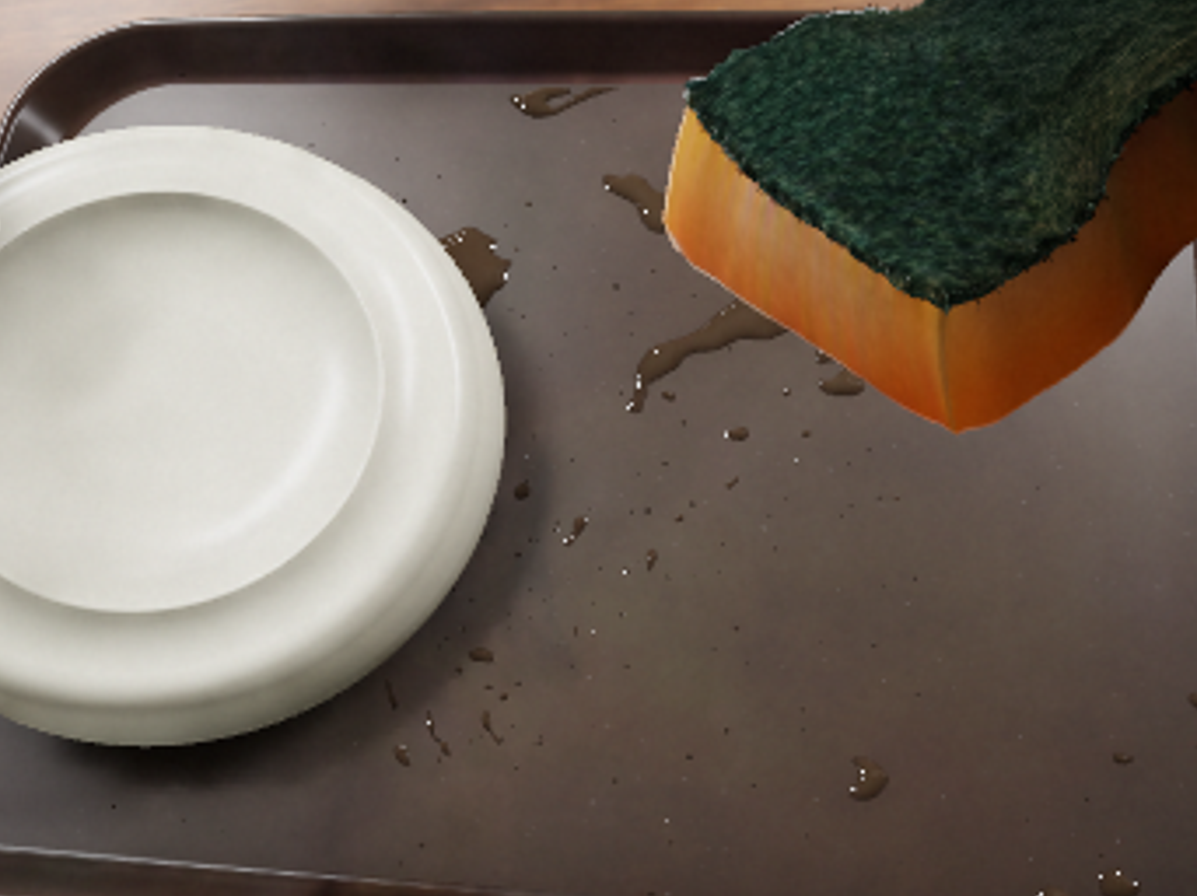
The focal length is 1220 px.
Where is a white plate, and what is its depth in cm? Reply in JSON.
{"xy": [250, 470], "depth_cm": 32.5}
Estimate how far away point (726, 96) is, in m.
0.156
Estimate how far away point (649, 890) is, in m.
0.306
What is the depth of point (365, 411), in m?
0.332
